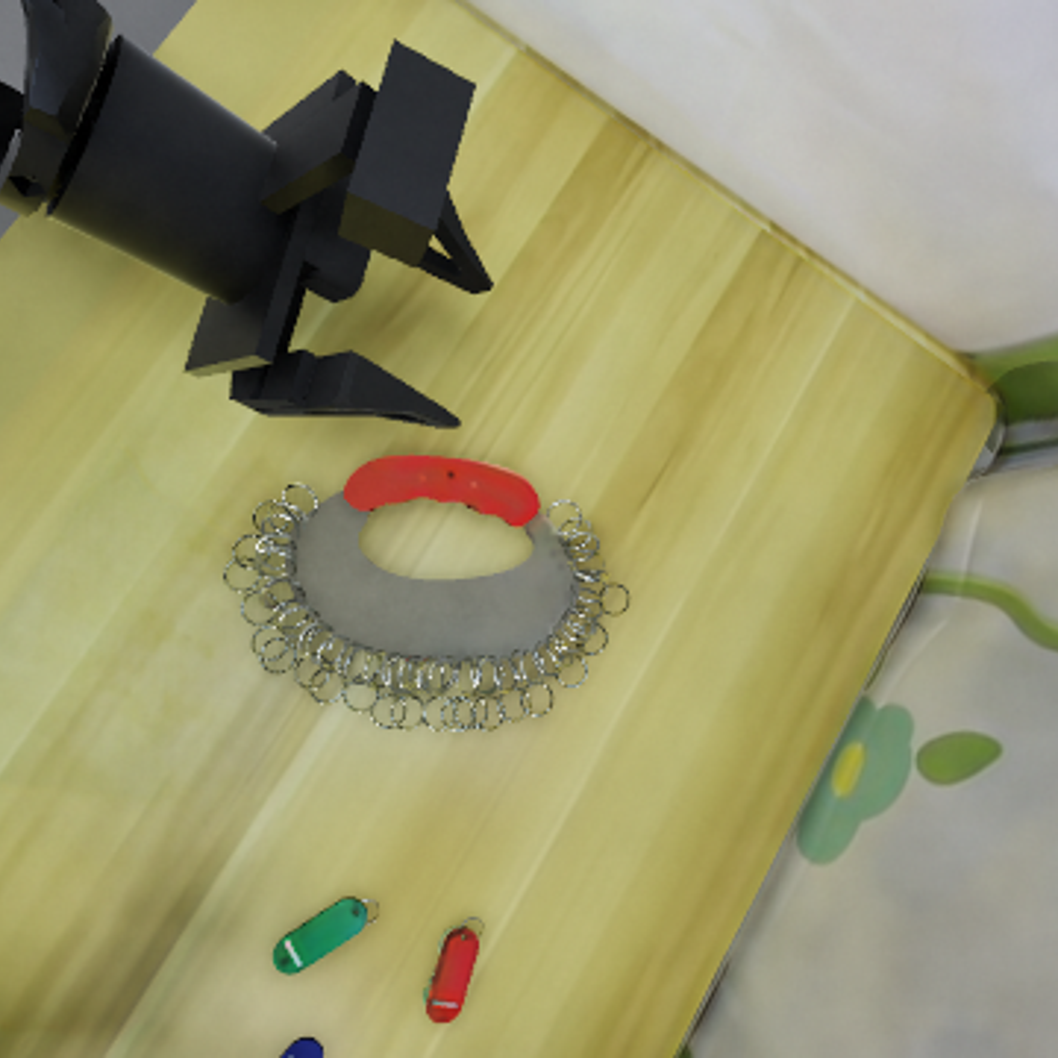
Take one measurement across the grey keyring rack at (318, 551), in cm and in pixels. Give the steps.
Actual span ~ 17.1 cm
Opposite edges: (426, 456), (426, 722)
Apparent span = 722 - 456 = 266 px
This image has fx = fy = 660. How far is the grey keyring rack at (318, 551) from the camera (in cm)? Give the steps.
Distance from the camera = focal length * actual span / apparent span = 660 * 17.1 / 266 = 42.4 cm
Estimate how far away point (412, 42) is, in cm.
45.9
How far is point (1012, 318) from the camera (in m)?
0.424
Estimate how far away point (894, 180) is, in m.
0.390
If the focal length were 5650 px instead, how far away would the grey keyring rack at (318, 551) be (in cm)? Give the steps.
Distance from the camera = focal length * actual span / apparent span = 5650 * 17.1 / 266 = 363.2 cm
